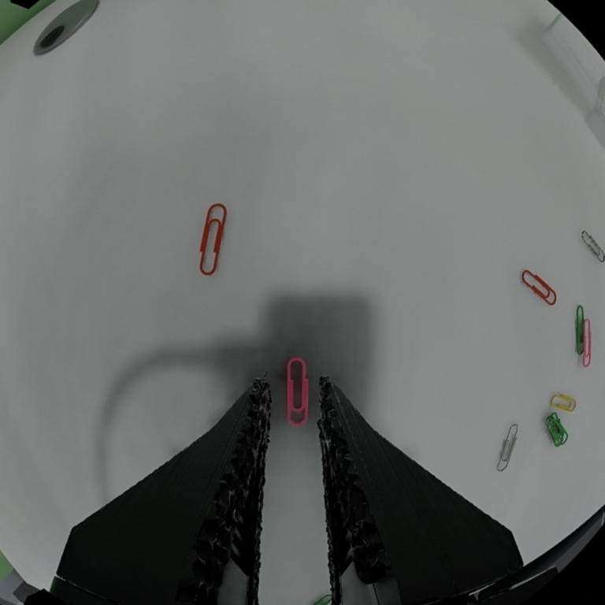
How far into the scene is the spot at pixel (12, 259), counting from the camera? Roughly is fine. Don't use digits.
Eleven centimetres.
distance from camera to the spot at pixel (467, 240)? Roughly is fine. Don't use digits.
Eleven centimetres.
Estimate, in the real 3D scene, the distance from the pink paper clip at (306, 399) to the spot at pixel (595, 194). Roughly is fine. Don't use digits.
Twenty-one centimetres.
